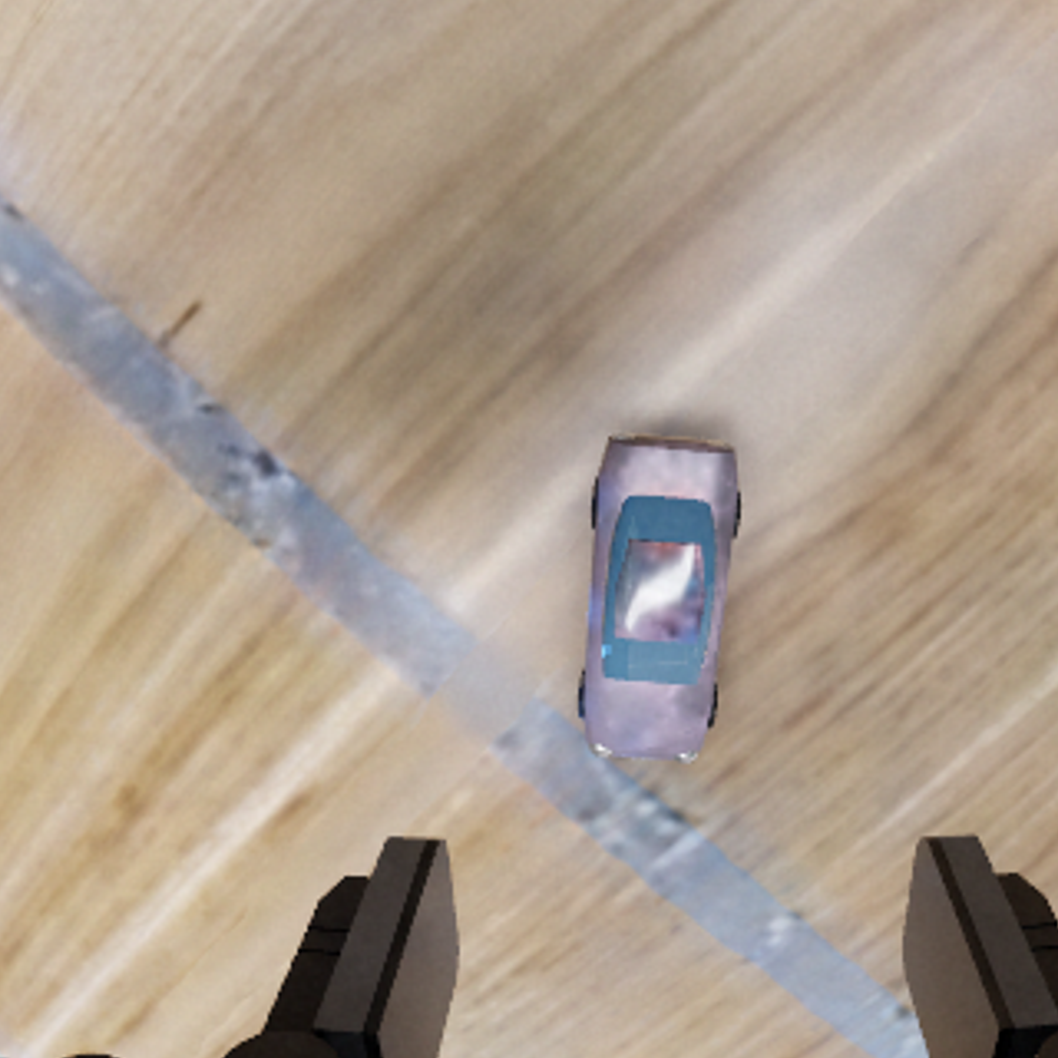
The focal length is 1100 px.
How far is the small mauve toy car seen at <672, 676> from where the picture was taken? around 22.4 cm
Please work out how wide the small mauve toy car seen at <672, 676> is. around 2.7 cm
